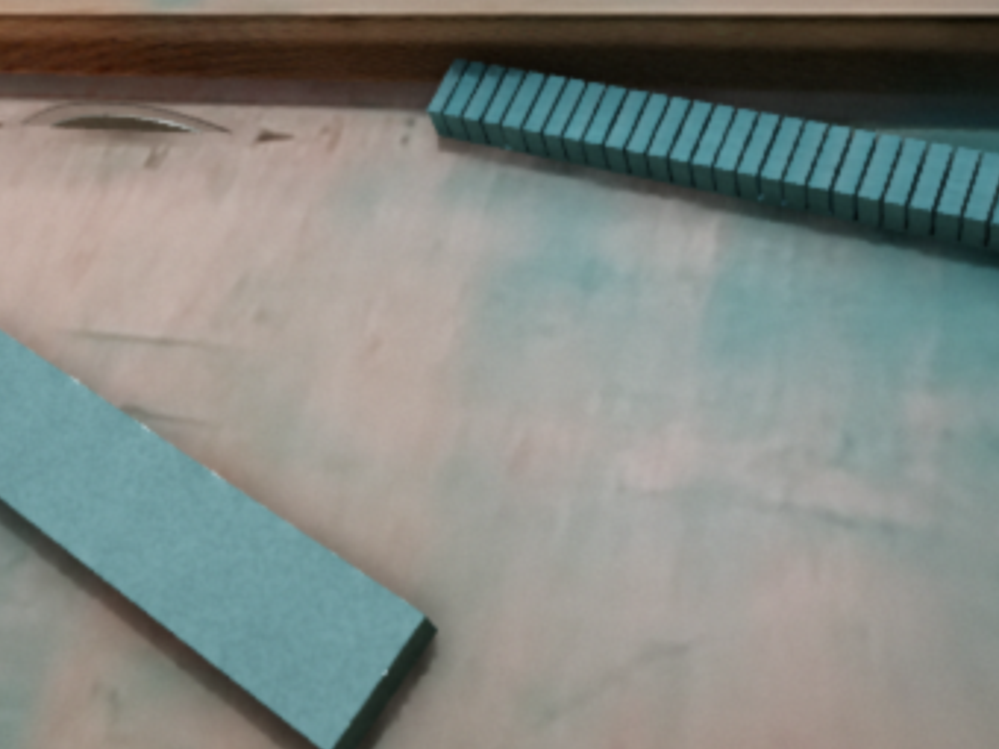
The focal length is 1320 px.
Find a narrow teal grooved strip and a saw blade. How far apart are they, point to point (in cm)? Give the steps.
Narrow teal grooved strip: pixel (738, 142), depth ≈ 46.0 cm
Saw blade: pixel (107, 118), depth ≈ 57.3 cm
Gap across the image ≈ 24.6 cm
Depth gap = 57.3 - 46.0 = 11.3 cm
Straight-line distance = √(gap across the image² + depth gap²) = √(24.6² + 11.3²) = 27.1 cm
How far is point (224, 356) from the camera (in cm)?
49.6
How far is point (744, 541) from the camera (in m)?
0.402
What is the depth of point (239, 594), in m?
0.424
